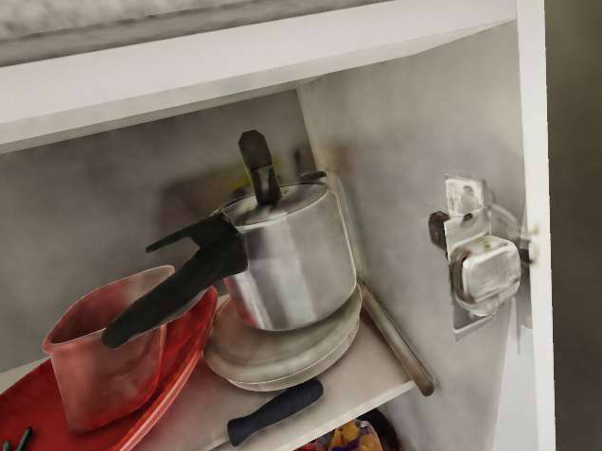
Q: What's the distance to the silver pot @ column 264, row 286 from the camera position? Give it in m. A rough figure will do.
A: 0.38 m
Q: Straight-line distance, the dark handled screwdriver @ column 247, row 425 to the silver pot @ column 264, row 286? Give it in m. A rough figure will do.
A: 0.14 m
Q: Quick check: width of the cabinet hinge @ column 469, row 235? Give it in m. A rough figure will do.
A: 0.03 m
Q: the dark handled screwdriver @ column 247, row 425 vs the cabinet hinge @ column 469, row 235, which is further away
A: The dark handled screwdriver
